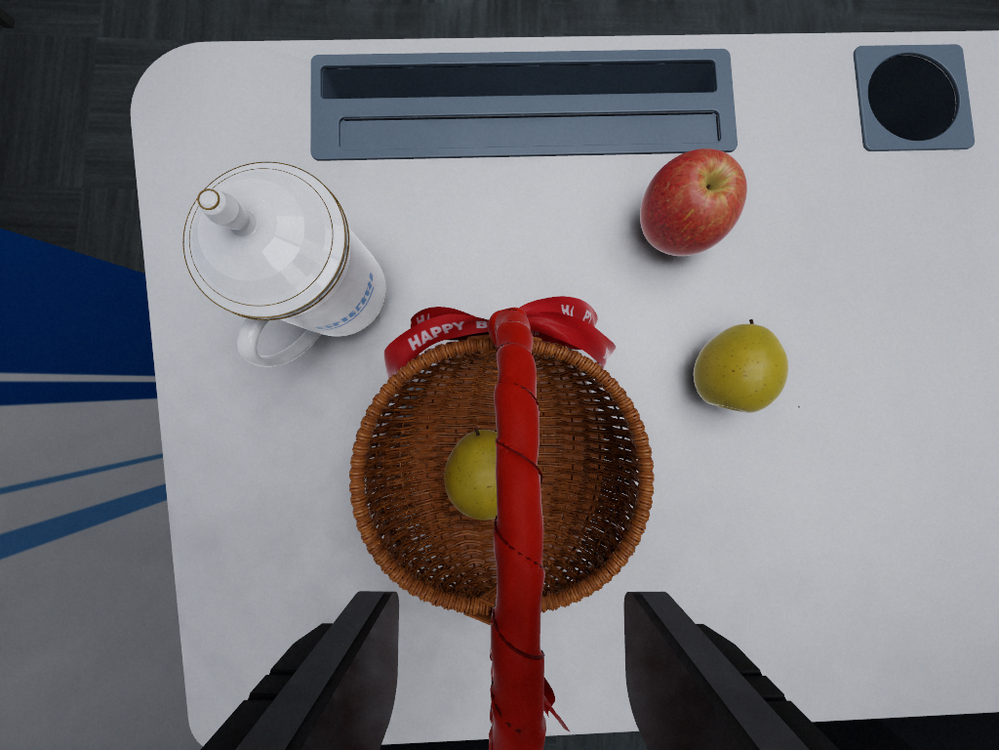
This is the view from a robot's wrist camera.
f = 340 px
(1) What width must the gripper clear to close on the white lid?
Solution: ~9.0cm
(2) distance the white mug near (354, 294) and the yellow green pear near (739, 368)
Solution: ~27.3cm
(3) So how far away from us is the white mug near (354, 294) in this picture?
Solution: ~23.0cm
